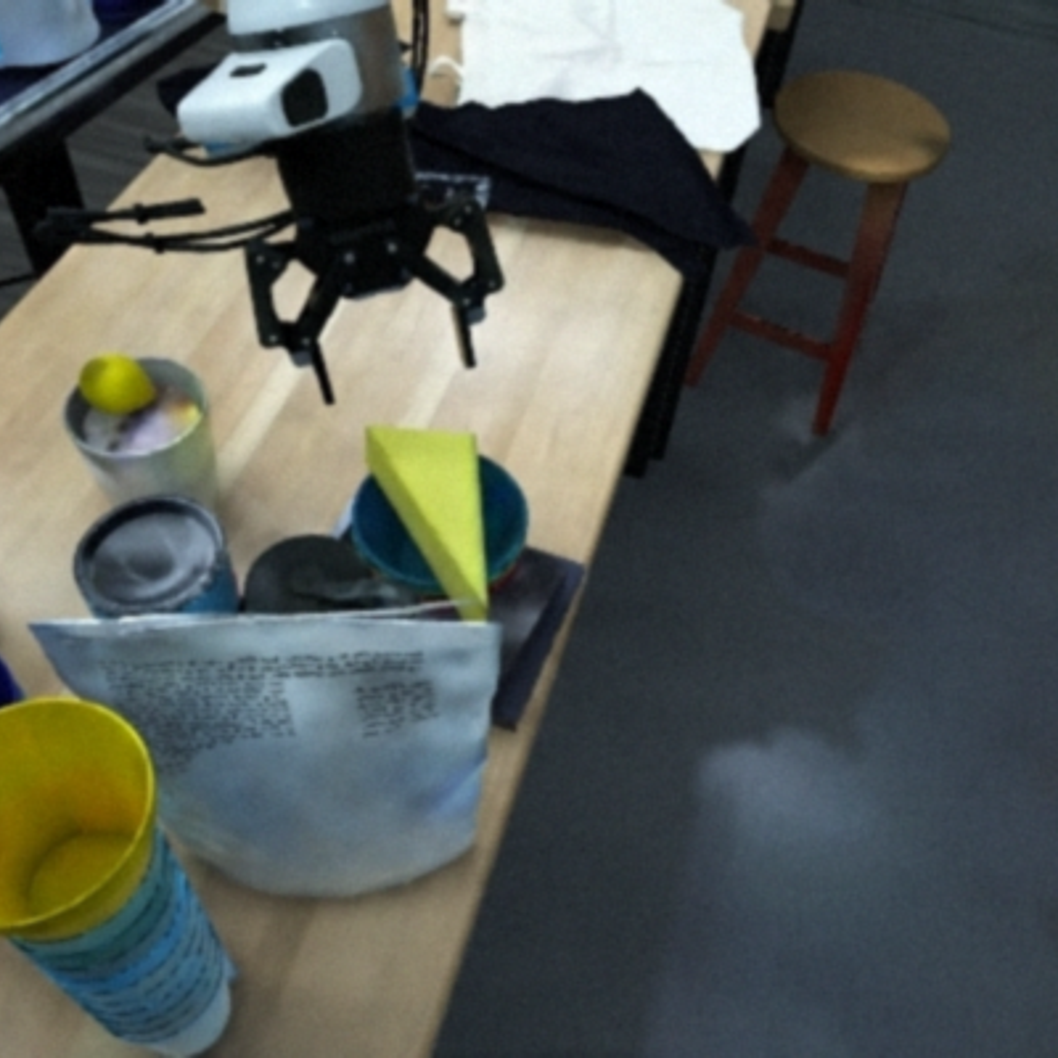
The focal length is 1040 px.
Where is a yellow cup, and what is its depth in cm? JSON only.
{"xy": [80, 813], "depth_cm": 44.8}
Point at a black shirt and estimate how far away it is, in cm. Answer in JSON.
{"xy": [591, 144], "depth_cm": 117.8}
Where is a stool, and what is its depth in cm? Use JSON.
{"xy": [850, 107], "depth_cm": 199.2}
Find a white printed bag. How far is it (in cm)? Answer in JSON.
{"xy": [366, 768], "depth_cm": 56.2}
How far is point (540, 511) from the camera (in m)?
0.882
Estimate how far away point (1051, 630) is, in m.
2.092
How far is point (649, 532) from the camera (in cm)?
216.0
